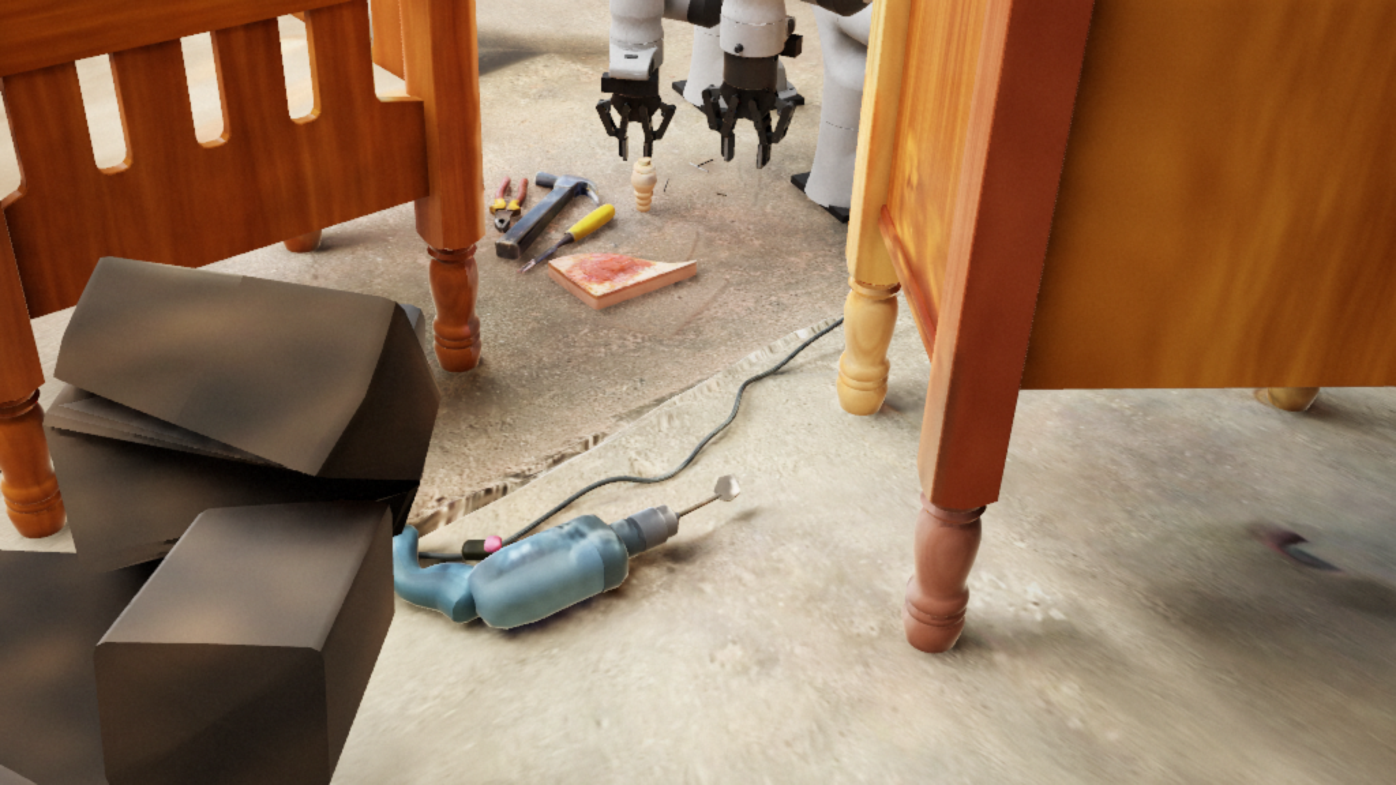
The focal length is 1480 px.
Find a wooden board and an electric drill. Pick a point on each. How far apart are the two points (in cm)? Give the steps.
Wooden board: at (588, 280), depth ≈ 223.8 cm
Electric drill: at (517, 577), depth ≈ 152.4 cm
Gap across the image ≈ 36.0 cm
Depth gap = 223.8 − 152.4 = 71.4 cm
Total distance = √(gap across the image² + depth gap²) = √(36.0² + 71.4²) = 80.0 cm
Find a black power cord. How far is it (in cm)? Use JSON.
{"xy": [646, 480], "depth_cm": 176.0}
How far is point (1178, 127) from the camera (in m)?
1.25
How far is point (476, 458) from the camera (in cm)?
187.4
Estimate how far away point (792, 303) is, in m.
2.25
